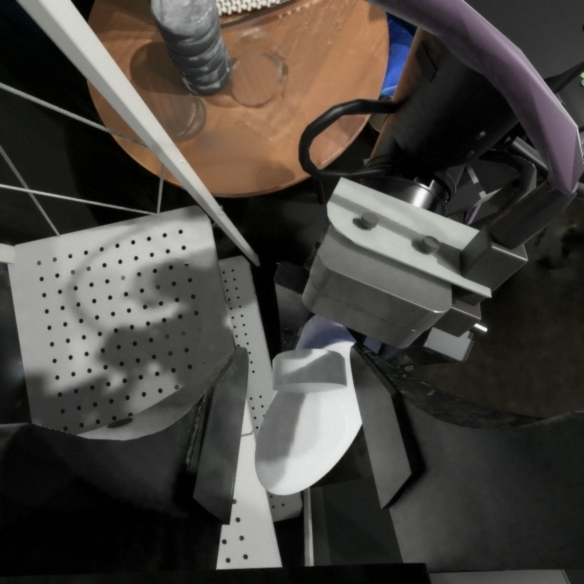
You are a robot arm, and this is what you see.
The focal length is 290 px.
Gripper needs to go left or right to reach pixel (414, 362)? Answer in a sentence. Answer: Relative to the gripper, pixel (414, 362) is on the right.
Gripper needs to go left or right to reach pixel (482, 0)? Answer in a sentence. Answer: Relative to the gripper, pixel (482, 0) is on the right.
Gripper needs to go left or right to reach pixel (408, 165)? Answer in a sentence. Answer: Relative to the gripper, pixel (408, 165) is on the right.
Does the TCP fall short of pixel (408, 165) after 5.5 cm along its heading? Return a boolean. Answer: True
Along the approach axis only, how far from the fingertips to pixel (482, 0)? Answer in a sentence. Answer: The approach-axis offset between the TCP and pixel (482, 0) is 5.1 cm.
